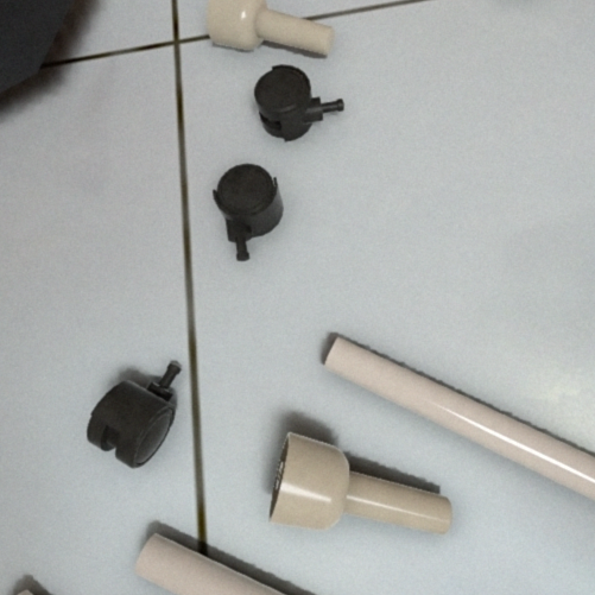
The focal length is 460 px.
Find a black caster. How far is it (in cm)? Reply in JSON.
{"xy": [149, 418], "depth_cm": 22.9}
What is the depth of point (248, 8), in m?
0.307
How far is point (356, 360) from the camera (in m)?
0.243
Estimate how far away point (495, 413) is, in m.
0.232
